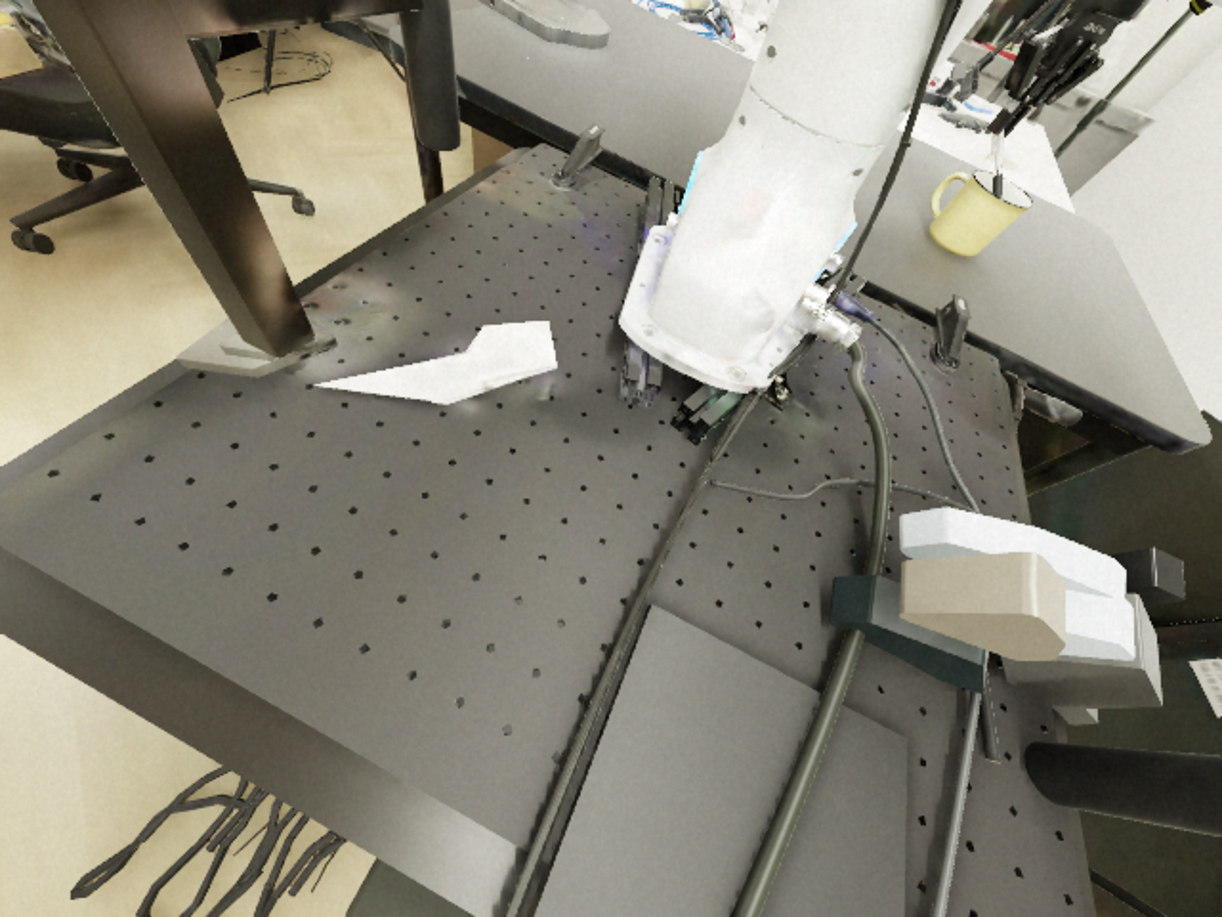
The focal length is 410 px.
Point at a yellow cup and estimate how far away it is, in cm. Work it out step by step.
Position in the image: (953, 230)
Endpoints: (947, 177), (996, 235)
Apparent span = √((996 - 947)² + (235 - 177)²) = 76 px
Actual span ≈ 12.4 cm
Depth = focal length × actual span / apparent span = 410 × 12.4 / 76 = 66.9 cm
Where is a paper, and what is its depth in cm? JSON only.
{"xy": [489, 369], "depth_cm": 33.7}
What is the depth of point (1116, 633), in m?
0.229
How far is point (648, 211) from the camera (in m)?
0.459
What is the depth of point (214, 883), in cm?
64.9
